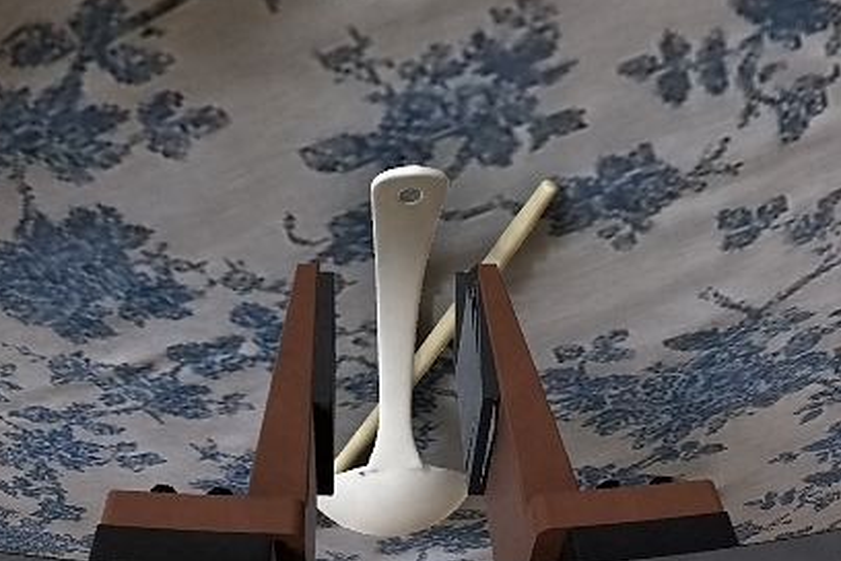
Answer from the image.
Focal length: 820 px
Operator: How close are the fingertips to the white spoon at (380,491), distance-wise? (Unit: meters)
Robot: 0.100
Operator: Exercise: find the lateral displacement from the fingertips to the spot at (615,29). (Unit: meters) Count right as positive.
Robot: 0.044
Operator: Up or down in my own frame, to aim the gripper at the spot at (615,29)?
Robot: up
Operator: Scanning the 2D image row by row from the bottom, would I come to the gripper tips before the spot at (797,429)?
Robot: no
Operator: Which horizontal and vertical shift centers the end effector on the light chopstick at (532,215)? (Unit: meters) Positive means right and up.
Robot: (0.033, 0.007)
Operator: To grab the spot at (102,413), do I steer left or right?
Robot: left
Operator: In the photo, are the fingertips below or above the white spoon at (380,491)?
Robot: above
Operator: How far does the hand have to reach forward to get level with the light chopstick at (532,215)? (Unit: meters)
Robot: 0.028
